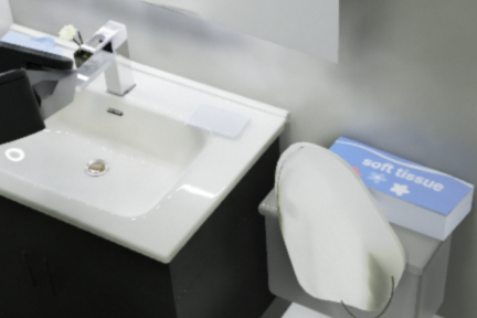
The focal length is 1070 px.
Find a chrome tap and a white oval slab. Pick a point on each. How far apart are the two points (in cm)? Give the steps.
Chrome tap: pixel (117, 74), depth ≈ 245.4 cm
White oval slab: pixel (321, 248), depth ≈ 233.6 cm
Gap across the image ≈ 61.5 cm
Depth gap = 245.4 - 233.6 = 11.8 cm
Straight-line distance = √(gap across the image² + depth gap²) = √(61.5² + 11.8²) = 62.6 cm
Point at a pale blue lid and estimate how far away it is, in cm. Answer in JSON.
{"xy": [208, 116], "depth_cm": 243.1}
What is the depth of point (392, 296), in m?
2.368
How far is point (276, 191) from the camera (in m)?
2.313
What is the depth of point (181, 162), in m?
2.483
